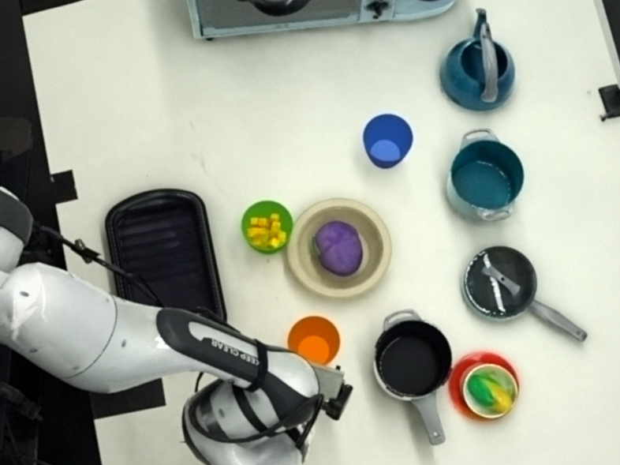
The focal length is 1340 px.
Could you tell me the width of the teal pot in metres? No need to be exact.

0.1 meters or so.

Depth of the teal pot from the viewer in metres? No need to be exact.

It's 2.1 meters away.

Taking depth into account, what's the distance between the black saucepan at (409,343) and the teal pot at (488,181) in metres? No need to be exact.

0.3 meters or so.

